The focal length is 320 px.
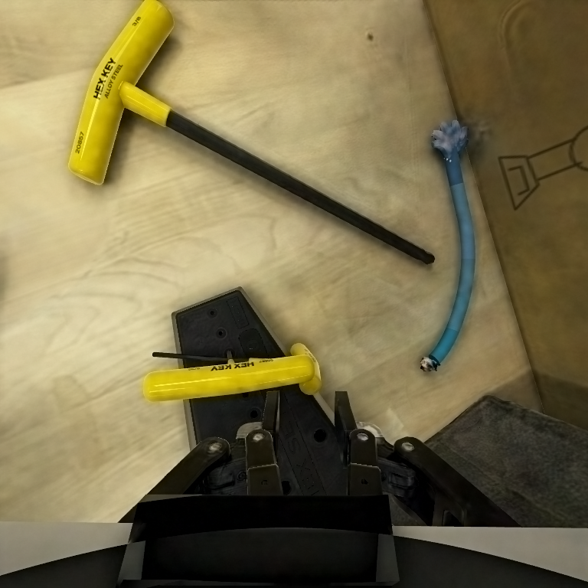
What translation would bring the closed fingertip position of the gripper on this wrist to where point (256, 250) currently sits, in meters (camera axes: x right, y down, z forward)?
(-0.038, -0.100, 0.071)

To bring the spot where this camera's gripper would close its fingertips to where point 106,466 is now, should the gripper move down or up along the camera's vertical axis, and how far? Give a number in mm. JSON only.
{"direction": "down", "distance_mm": 62}

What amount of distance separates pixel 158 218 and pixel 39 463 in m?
0.191

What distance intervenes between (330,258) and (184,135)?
147mm

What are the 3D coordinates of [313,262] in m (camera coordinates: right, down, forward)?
(0.017, -0.027, 0.276)

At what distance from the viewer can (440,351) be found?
30.6 centimetres

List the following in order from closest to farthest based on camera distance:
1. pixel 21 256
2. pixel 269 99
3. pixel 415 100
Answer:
pixel 21 256, pixel 269 99, pixel 415 100

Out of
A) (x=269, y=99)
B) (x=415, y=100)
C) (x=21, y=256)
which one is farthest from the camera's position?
(x=415, y=100)

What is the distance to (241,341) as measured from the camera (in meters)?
0.239

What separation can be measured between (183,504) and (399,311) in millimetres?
306

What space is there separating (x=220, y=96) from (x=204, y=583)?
0.290 m

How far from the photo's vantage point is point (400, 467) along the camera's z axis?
5.28 inches

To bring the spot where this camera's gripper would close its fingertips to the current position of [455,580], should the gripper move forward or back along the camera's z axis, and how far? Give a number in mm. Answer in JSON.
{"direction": "back", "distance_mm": 175}

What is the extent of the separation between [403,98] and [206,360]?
285mm

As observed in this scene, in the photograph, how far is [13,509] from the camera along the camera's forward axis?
221 mm

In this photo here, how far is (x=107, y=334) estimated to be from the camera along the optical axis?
233 millimetres

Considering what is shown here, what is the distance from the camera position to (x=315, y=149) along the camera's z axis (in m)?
0.271

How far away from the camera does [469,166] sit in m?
0.319

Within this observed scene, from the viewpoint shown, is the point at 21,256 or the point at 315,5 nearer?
the point at 21,256

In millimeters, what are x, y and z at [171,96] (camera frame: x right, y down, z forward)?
(-91, -146, 237)

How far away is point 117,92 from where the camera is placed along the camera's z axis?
0.210 m

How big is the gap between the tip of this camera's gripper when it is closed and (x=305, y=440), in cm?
6.8

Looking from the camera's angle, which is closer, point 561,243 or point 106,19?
point 106,19

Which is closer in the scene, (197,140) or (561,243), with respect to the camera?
(197,140)

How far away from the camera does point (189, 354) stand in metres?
0.230

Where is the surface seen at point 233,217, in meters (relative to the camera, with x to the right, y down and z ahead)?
(-0.048, -0.060, 0.254)

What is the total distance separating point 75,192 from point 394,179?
0.257 meters
